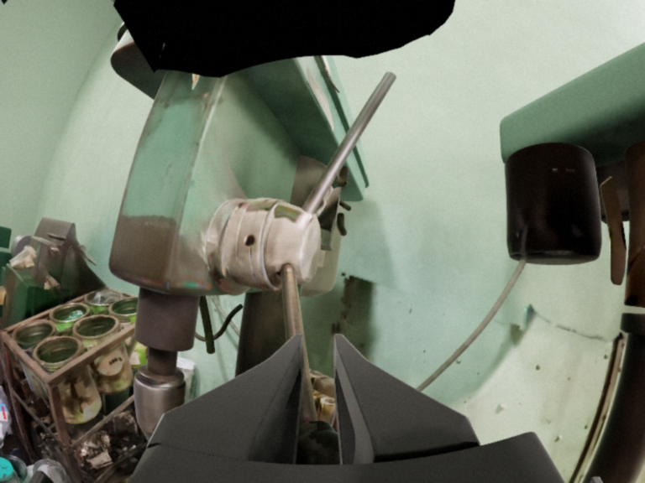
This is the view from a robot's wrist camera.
Input: Tell me how far into the scene the dark cord at (211,341) sits, measured from the camera.
Output: Measured from the camera, the dark cord at (211,341) is 32.8 cm away.
Input: Estimate the camera's range to the green jar at (33,331).
Output: As far as I can tell, the green jar at (33,331) is 46.9 cm from the camera.
Input: Compare the mint-green drill press cover at (343,97) with the surface at (275,118): which one is closer to the camera?
Output: Measured from the camera, the closer of the mint-green drill press cover at (343,97) and the surface at (275,118) is the surface at (275,118).
Input: Give an estimate of the distance between the dark cord at (211,341) and the mint-green drill press cover at (343,97).
Output: The dark cord at (211,341) and the mint-green drill press cover at (343,97) are 33.2 cm apart.
Input: nearer the camera? the surface at (146,189) or the surface at (231,282)
Output: Between the surface at (231,282) and the surface at (146,189), the nearer to the camera turns out to be the surface at (146,189).
Input: What's the z-distance of the surface at (215,230) from the camera?
Output: The distance between the camera and the surface at (215,230) comes out to 19.3 cm.
Input: So how much further back is the surface at (46,355) than the surface at (151,453), then?
Output: Relative to the camera, the surface at (46,355) is deeper than the surface at (151,453) by 38.8 cm.
